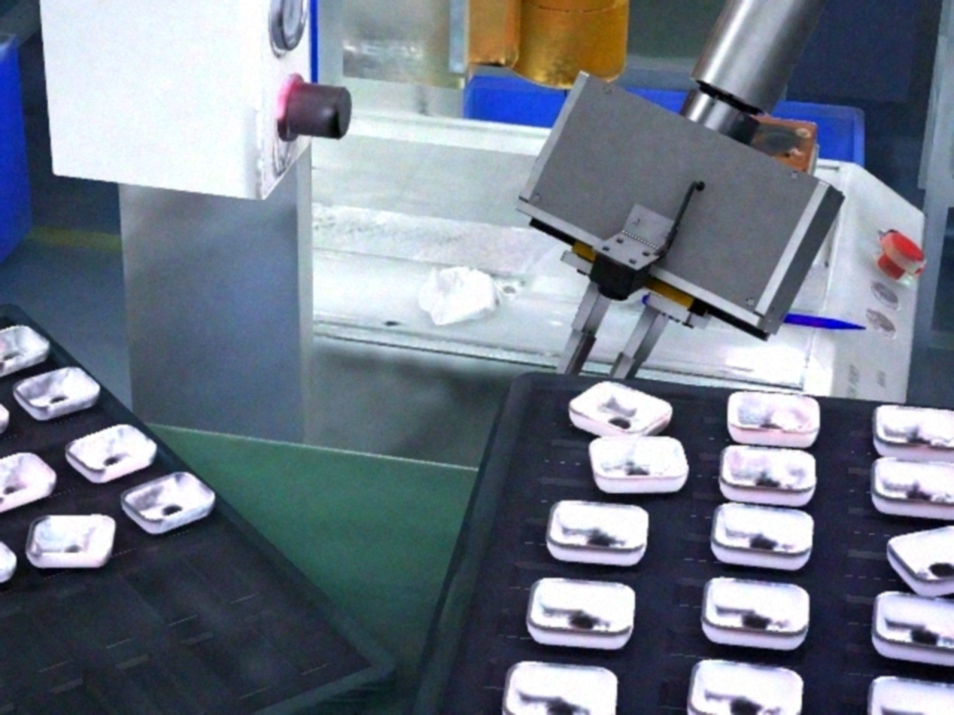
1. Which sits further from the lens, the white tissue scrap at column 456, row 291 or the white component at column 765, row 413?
the white tissue scrap
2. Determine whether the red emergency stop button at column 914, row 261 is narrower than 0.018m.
nope
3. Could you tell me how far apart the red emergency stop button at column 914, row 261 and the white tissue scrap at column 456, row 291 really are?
approx. 0.32m
